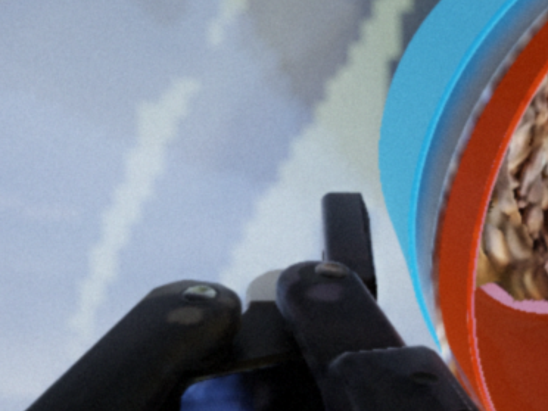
- z offset the point at <112, 81> from the point at <336, 349> (millimetres): 92
- the blue bowl at <463, 13> vs the point at <389, 34> farther: point at <389, 34>
- distance from camera to the point at <30, 268> (millimetres): 213
- camera range to the point at <308, 61> (millimetres): 210
- the blue bowl at <463, 13> to the point at <389, 34> straight line (millimetres): 32
